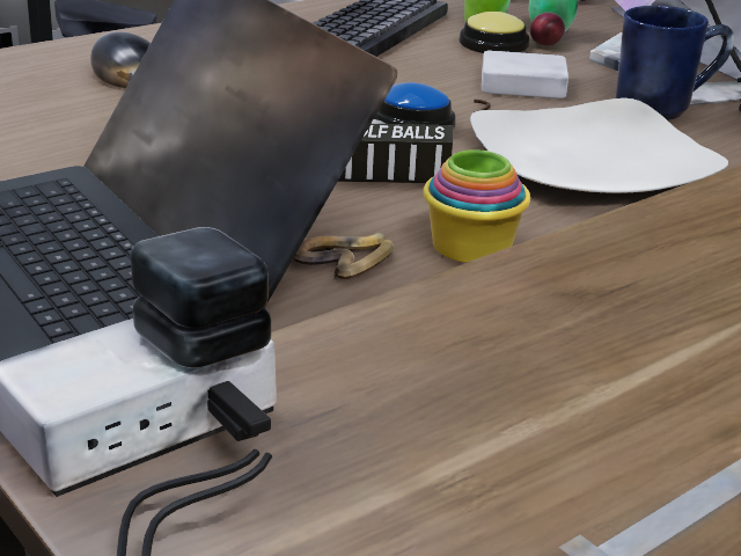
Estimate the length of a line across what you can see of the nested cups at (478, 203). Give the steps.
Physical span ≈ 8.3 cm
Edges: (429, 213), (530, 193)
Span in pixels = √((530 - 429)² + (213 - 193)²) = 103 px
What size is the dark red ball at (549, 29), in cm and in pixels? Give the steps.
Physical span ≈ 4.1 cm
Edges: (530, 29), (564, 29)
Span in pixels = 564 - 530 = 34 px
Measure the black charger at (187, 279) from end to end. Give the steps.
Physical span ≈ 7.2 cm
Edges: (138, 291), (263, 262)
Span in pixels = √((263 - 138)² + (291 - 262)²) = 128 px
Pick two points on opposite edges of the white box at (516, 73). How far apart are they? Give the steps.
Physical span ≈ 9.4 cm
Edges: (481, 71), (568, 77)
Span in pixels = √((568 - 481)² + (77 - 71)²) = 87 px
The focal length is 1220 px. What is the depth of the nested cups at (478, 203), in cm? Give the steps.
Distance = focal length · physical span / span in pixels = 1220 · 8.3 / 103 = 98.3 cm
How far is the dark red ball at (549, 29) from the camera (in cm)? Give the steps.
Distance = focal length · physical span / span in pixels = 1220 · 4.1 / 34 = 147.1 cm
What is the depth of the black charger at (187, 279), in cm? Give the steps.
Distance = focal length · physical span / span in pixels = 1220 · 7.2 / 128 = 68.6 cm
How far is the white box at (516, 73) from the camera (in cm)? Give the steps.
Distance = focal length · physical span / span in pixels = 1220 · 9.4 / 87 = 131.8 cm
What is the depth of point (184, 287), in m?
0.63
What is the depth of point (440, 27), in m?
1.54
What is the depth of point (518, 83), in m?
1.33
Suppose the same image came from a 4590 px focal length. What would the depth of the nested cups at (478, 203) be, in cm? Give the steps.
Distance = focal length · physical span / span in pixels = 4590 · 8.3 / 103 = 369.9 cm
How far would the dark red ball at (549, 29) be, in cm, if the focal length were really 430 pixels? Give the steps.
Distance = focal length · physical span / span in pixels = 430 · 4.1 / 34 = 51.9 cm
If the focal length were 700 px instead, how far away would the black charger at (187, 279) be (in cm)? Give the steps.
Distance = focal length · physical span / span in pixels = 700 · 7.2 / 128 = 39.4 cm
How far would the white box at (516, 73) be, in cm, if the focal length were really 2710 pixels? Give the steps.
Distance = focal length · physical span / span in pixels = 2710 · 9.4 / 87 = 292.8 cm
